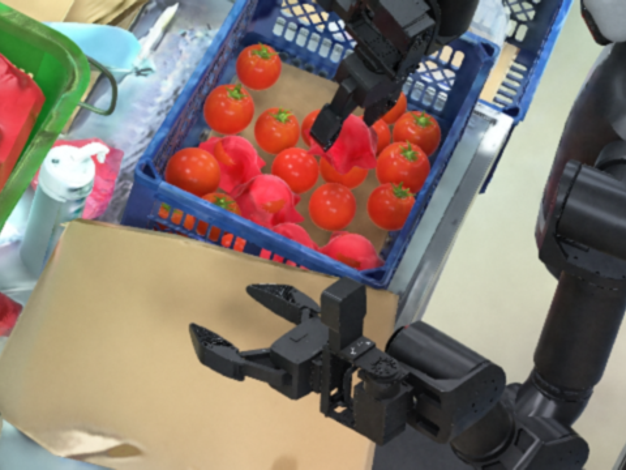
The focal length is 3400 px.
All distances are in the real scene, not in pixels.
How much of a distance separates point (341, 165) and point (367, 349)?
0.633 meters

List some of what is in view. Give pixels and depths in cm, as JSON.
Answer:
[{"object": "red tomato", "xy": [281, 127], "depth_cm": 441.8}]

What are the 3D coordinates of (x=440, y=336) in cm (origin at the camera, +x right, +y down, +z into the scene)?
(14.2, 11.3, 379.6)

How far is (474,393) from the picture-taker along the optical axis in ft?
12.309

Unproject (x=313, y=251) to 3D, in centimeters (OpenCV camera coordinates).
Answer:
(0.1, 2.0, 416.1)

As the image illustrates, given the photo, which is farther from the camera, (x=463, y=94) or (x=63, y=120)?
(x=463, y=94)

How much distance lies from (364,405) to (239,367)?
0.505 feet

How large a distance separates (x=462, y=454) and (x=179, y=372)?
38.1 cm

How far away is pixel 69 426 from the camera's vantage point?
407.1cm

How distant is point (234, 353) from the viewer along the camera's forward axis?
12.451 ft

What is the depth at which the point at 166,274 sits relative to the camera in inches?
162.26

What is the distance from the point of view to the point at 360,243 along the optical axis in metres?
4.313

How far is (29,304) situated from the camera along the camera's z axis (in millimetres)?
4102

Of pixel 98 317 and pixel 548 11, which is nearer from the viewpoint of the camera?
pixel 98 317

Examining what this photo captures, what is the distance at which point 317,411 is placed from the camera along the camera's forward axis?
411.9 centimetres

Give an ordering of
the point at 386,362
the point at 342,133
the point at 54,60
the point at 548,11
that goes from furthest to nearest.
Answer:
1. the point at 548,11
2. the point at 342,133
3. the point at 54,60
4. the point at 386,362

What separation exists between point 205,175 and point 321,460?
0.435 m

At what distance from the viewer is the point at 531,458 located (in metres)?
3.931
